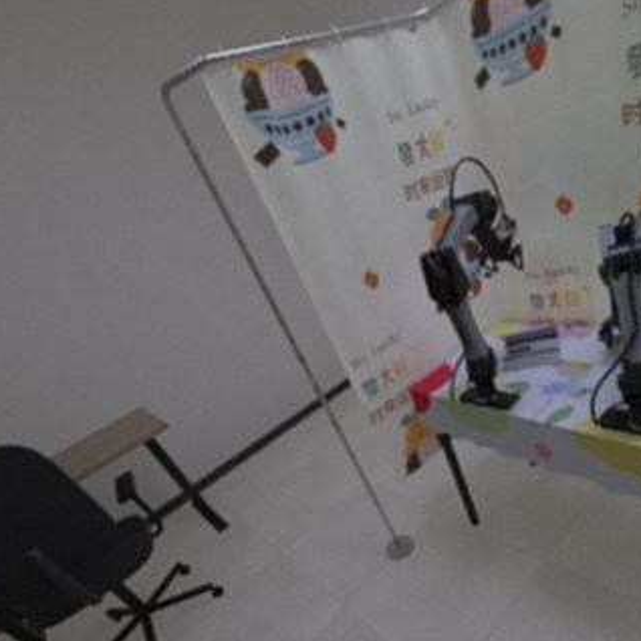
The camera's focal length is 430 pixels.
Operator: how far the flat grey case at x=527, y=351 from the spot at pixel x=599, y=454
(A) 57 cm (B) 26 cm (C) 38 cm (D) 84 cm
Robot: (A) 57 cm
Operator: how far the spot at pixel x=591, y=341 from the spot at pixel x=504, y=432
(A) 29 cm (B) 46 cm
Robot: (B) 46 cm
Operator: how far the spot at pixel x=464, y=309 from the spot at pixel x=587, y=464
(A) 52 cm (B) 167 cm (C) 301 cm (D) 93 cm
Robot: (A) 52 cm
